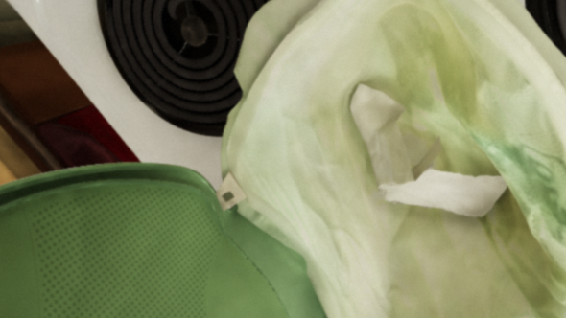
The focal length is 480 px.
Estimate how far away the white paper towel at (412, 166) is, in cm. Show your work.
Physical span ≈ 13.6 cm
Endpoints: (357, 127), (481, 216)
Apparent span = √((481 - 357)² + (216 - 127)²) = 153 px
Depth = focal length × physical span / apparent span = 480 × 13.6 / 153 = 42.7 cm
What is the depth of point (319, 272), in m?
0.34
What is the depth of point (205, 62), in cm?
52.6
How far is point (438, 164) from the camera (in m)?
0.46
